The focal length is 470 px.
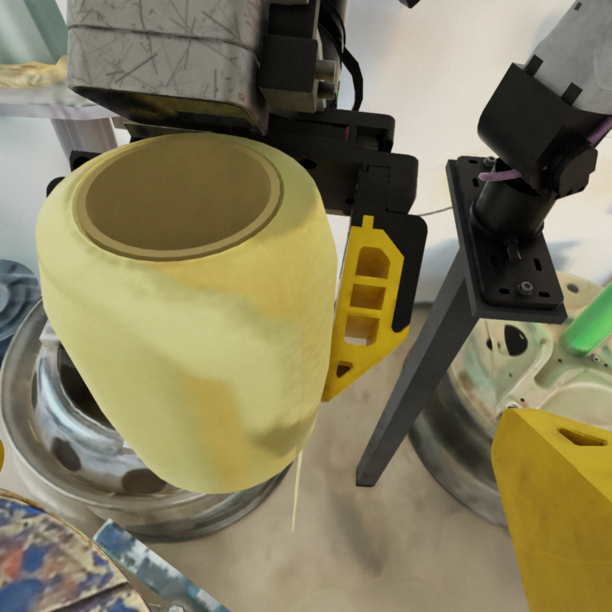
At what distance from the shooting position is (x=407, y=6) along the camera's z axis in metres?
0.20

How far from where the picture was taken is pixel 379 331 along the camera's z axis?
161 millimetres

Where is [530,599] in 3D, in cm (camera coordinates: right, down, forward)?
(3.7, 4.8, 7.8)

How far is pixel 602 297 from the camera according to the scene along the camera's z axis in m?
0.91

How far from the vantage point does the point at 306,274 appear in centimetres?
10.5

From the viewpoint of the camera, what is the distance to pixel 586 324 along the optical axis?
3.126 ft

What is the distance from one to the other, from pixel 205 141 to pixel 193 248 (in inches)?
1.63

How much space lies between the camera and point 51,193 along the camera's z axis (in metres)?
0.11

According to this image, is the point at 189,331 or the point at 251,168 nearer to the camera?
the point at 189,331

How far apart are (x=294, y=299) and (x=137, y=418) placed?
2.00 inches

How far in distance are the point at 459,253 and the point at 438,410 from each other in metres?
0.70

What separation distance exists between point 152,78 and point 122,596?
1.111 feet

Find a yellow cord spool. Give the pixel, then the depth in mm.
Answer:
(242,317), 97 mm

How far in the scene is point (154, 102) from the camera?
0.355 ft

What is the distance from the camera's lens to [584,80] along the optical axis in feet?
1.04

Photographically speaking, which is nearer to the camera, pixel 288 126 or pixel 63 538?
pixel 288 126

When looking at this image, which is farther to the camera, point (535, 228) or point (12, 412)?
point (12, 412)

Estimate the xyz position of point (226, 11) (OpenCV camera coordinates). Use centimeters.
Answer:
(-1.6, -6.0, 9.7)
